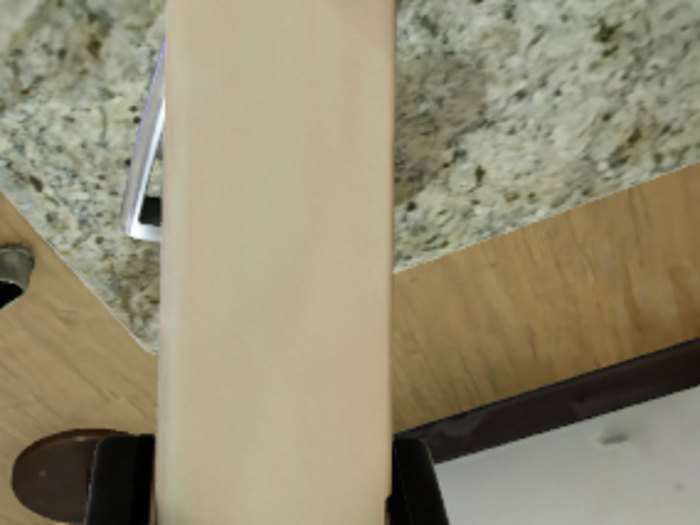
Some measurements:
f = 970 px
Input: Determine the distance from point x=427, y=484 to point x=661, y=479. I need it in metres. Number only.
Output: 1.993
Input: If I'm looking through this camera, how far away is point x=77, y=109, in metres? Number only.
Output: 0.446
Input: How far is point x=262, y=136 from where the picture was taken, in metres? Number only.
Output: 0.095
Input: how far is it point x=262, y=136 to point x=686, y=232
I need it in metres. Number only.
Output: 1.887
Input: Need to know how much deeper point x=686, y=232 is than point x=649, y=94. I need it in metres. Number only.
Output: 1.380
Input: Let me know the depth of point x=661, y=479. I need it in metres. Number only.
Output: 1.961
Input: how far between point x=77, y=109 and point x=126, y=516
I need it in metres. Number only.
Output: 0.382
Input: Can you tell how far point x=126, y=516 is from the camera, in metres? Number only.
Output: 0.091
